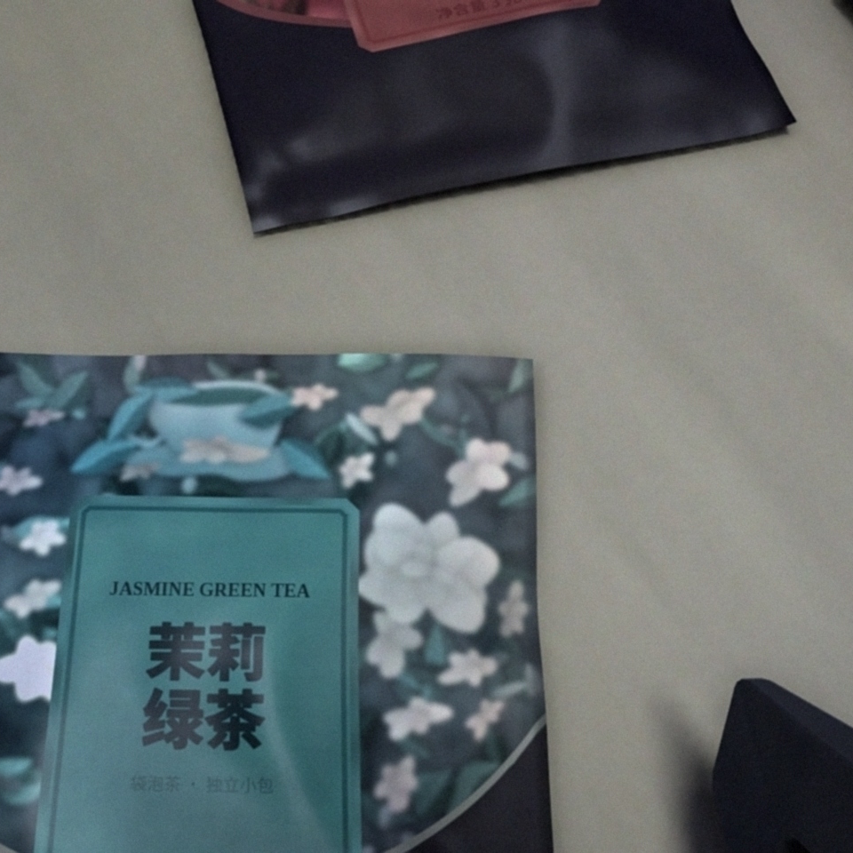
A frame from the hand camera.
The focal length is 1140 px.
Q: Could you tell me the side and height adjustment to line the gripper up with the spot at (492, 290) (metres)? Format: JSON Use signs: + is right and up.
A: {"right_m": 0.029, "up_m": 0.023}
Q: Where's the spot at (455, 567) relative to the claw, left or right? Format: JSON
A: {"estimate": "right"}
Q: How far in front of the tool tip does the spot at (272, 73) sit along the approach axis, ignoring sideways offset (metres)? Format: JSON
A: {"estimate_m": 0.086}
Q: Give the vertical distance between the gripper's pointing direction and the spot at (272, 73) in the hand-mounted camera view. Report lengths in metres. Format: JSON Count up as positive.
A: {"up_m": 0.048}
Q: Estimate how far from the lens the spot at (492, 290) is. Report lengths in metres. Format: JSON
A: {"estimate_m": 0.157}
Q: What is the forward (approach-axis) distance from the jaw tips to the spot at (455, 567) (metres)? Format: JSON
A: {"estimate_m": 0.029}
